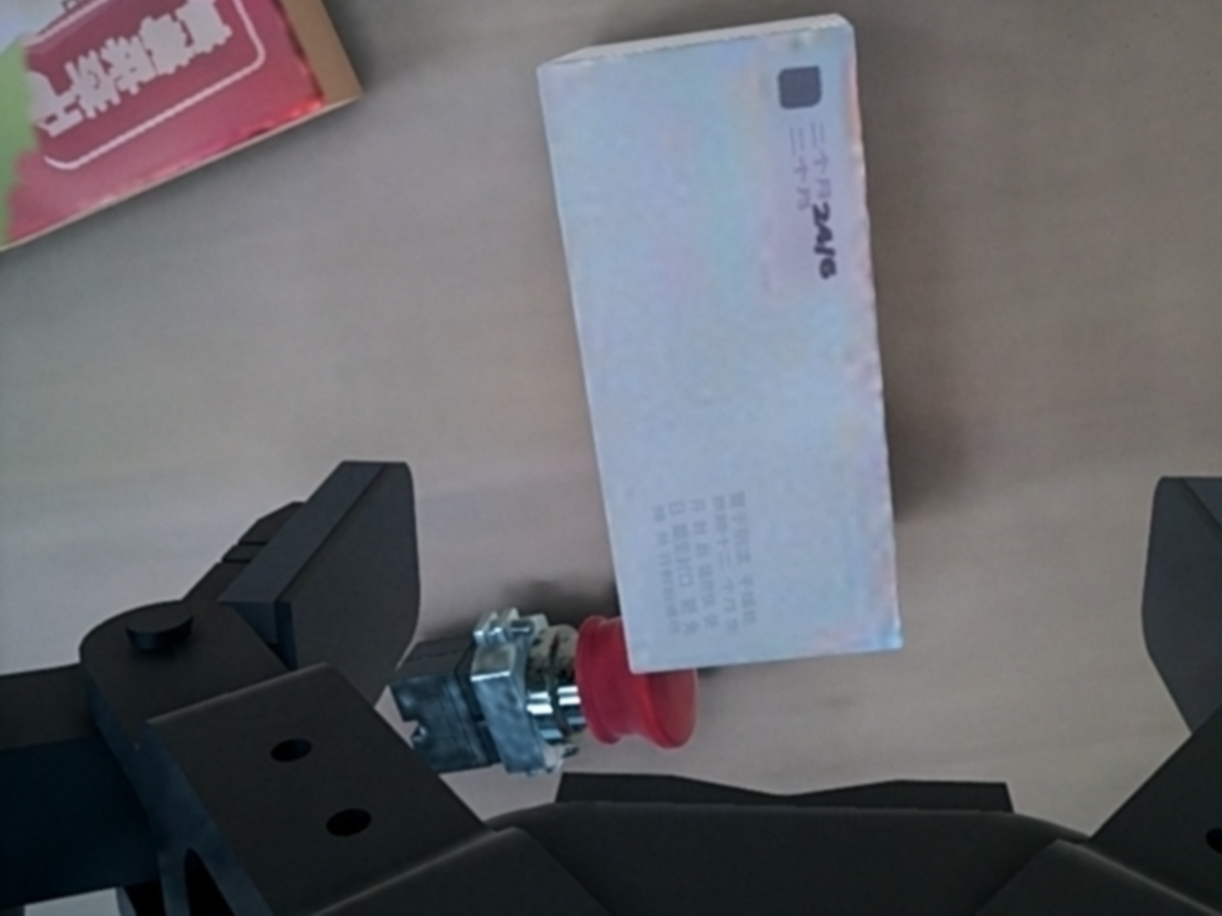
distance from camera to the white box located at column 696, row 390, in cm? 24.9 centimetres
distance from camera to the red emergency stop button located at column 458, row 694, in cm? 31.2 centimetres
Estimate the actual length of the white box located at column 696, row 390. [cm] 12.7 centimetres
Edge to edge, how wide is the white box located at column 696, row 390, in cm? 5.8 centimetres
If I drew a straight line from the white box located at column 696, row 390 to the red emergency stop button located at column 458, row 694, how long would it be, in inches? 4.6 inches
